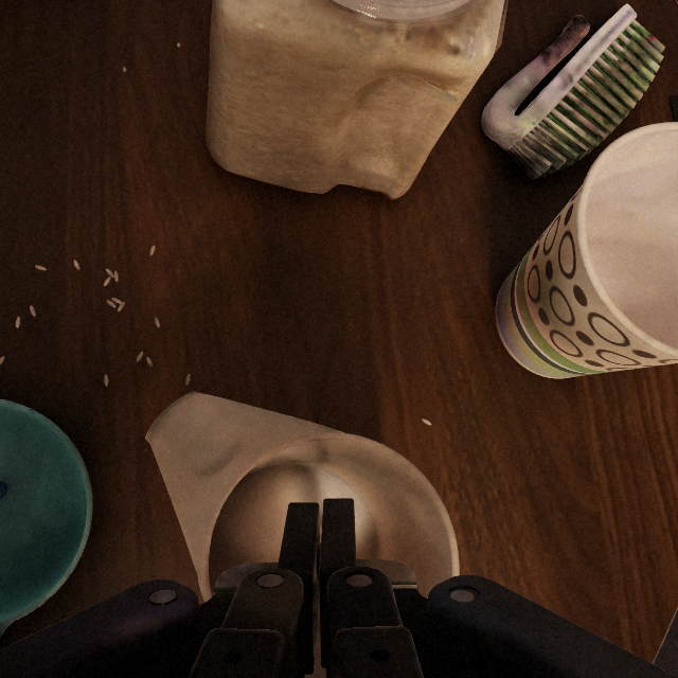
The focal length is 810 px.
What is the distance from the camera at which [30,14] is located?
37.3cm

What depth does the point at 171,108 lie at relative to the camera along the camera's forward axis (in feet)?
1.232

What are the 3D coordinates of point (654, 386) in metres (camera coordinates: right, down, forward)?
(0.152, 0.023, 0.390)

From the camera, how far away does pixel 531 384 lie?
1.241ft

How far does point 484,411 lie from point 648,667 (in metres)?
0.253

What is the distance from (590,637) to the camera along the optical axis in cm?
12.7

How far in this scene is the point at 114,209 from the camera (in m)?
0.360

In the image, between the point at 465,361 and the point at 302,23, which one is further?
the point at 465,361

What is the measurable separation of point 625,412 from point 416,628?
27.4cm

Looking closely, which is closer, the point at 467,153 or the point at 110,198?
the point at 110,198

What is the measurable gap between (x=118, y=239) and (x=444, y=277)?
150 mm

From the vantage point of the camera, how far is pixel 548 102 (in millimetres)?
390

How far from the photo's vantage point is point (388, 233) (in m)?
0.382

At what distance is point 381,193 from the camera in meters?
0.386

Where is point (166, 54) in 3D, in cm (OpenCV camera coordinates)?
(-8.1, -13.4, 38.1)

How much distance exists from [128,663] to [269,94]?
0.213m

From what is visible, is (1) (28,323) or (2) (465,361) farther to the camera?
(2) (465,361)

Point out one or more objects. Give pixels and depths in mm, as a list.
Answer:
- scrub brush [584, 125]: 403 mm
